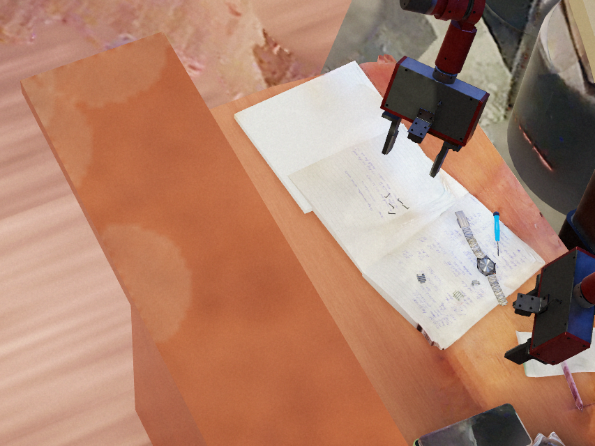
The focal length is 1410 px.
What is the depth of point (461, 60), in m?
2.17
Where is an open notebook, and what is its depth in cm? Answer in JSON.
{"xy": [351, 201], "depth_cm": 233.7}
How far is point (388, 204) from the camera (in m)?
2.34
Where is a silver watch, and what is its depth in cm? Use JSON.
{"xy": [482, 266], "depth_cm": 229.0}
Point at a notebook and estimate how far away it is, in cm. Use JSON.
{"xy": [341, 106], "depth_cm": 245.9}
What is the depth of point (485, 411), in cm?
213.2
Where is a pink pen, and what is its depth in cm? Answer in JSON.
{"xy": [578, 403], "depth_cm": 216.9}
